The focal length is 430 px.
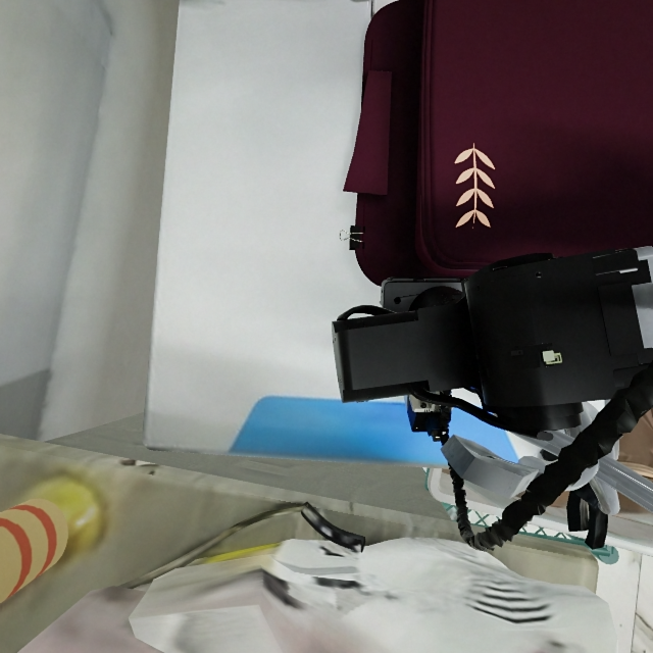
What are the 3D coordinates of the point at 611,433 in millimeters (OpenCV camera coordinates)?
(93, 35, 140)

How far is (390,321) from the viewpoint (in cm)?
27.8

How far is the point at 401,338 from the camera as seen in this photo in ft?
0.83

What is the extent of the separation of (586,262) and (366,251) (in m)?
0.29

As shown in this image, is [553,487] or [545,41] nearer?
[553,487]

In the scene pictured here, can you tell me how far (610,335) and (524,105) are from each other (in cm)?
32.4

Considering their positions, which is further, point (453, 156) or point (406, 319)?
point (453, 156)

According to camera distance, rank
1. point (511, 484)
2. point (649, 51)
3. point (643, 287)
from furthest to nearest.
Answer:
1. point (649, 51)
2. point (511, 484)
3. point (643, 287)

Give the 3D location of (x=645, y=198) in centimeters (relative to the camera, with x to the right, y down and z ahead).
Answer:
(31.8, -12.8, 42.7)

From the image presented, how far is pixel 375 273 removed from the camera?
1.537ft

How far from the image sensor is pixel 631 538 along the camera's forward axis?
1.926ft

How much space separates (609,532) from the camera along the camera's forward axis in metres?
0.59

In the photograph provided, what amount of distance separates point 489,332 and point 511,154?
0.28 metres

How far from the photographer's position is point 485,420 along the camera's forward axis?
240 mm

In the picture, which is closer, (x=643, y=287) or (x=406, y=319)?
(x=643, y=287)

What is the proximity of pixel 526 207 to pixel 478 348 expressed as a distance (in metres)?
0.25

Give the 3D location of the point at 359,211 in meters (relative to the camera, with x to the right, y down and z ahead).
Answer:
(0.037, -0.127, 0.474)

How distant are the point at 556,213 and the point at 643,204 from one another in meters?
0.10

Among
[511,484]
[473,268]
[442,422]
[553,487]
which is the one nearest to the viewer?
[553,487]

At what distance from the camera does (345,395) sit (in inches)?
10.75

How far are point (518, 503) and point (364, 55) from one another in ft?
1.66

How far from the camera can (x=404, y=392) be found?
0.28m

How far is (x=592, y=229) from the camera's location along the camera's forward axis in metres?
0.41
